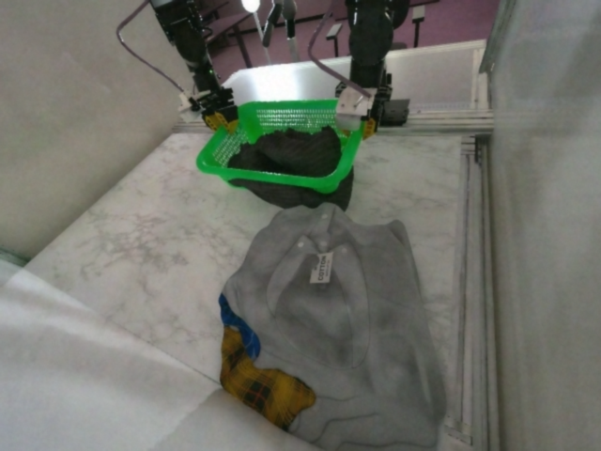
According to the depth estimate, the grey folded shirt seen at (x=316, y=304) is 320 mm from the camera.
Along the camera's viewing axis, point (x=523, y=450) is 262 mm out.
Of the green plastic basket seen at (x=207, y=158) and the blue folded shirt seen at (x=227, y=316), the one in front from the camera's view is the blue folded shirt.
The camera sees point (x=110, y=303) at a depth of 547 mm.
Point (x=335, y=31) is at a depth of 1748 mm.
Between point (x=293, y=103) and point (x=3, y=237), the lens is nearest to point (x=293, y=103).
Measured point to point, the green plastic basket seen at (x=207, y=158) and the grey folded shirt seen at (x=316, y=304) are 447 mm apart.
